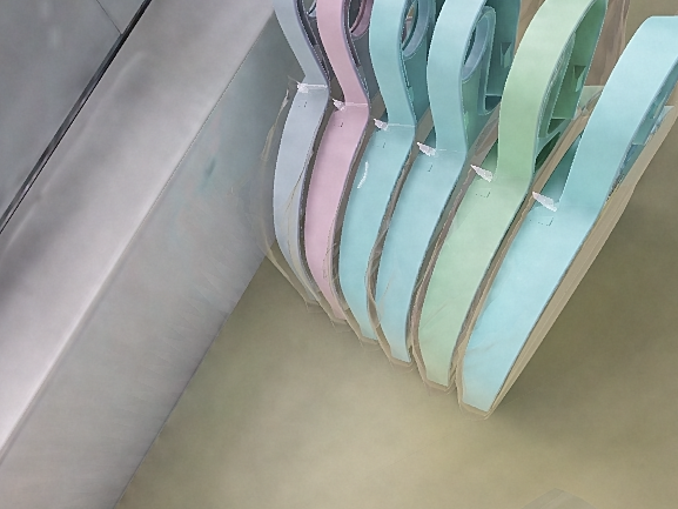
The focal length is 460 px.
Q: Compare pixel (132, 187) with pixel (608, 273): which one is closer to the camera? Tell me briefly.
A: Pretty sure it's pixel (132, 187).
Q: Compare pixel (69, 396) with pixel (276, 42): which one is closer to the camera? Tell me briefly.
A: Pretty sure it's pixel (69, 396).
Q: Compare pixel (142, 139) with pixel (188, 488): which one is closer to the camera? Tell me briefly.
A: Pretty sure it's pixel (142, 139).
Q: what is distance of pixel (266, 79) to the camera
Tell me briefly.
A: 27.2 cm, roughly.
